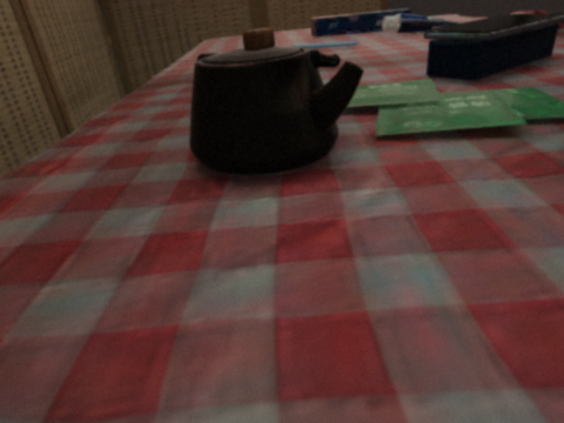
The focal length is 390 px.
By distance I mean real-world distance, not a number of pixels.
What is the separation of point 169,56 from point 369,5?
76.4cm

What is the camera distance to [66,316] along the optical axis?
0.138m

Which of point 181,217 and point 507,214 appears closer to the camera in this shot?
point 507,214

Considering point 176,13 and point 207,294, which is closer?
point 207,294

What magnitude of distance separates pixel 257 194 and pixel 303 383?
0.120 metres

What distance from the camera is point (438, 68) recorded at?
0.408 meters

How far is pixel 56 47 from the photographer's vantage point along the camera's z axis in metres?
0.894

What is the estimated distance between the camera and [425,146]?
25.0 centimetres

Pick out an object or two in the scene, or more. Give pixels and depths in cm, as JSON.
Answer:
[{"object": "green packet", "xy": [396, 115], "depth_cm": 29.5}, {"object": "black teapot", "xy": [281, 99], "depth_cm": 21.1}, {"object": "teapot lid", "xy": [264, 38], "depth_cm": 23.2}, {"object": "black smartphone", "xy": [524, 22], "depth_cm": 38.8}]

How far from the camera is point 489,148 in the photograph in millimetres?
238

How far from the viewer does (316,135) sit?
0.226 meters

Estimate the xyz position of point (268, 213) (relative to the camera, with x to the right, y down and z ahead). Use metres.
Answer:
(-0.007, 0.001, 0.191)

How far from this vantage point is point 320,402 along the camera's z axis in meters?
0.101

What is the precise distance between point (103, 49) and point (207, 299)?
130.3 centimetres

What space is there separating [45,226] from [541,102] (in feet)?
1.110

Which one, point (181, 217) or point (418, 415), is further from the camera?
point (181, 217)

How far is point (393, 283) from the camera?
138mm

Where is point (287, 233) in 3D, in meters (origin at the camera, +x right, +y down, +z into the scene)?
(0.002, 0.010, 0.174)
